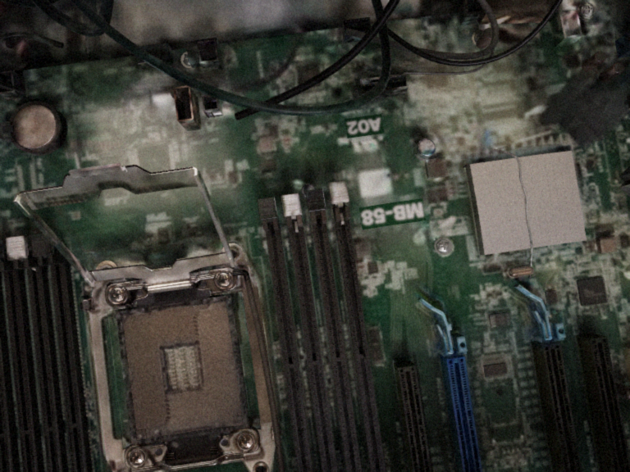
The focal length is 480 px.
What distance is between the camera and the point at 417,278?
215 mm

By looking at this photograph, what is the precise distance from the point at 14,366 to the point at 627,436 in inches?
10.55

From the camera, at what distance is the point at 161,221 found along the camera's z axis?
216 mm

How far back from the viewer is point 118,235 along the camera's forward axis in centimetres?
21.6

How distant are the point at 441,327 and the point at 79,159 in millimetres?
179

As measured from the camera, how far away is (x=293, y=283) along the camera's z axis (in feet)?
0.702

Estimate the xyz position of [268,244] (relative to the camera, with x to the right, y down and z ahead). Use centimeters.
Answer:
(-2.0, 0.4, 21.0)

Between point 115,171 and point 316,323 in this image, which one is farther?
point 316,323

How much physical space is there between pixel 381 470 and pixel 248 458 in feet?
0.188

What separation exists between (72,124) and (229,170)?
0.244ft

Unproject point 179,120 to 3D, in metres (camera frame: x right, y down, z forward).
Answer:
(-0.058, -0.049, 0.205)

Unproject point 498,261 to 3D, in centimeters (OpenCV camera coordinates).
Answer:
(8.2, 1.2, 21.5)

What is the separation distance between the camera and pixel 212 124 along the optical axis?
0.718 ft

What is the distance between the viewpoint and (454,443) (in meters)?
0.208

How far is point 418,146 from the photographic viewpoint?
0.210 metres

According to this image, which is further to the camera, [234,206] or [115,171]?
[234,206]

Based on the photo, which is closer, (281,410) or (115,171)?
(115,171)

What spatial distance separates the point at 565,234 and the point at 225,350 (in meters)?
0.156

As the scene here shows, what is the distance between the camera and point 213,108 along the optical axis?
210mm

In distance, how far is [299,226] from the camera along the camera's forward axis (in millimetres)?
208

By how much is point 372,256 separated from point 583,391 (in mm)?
110
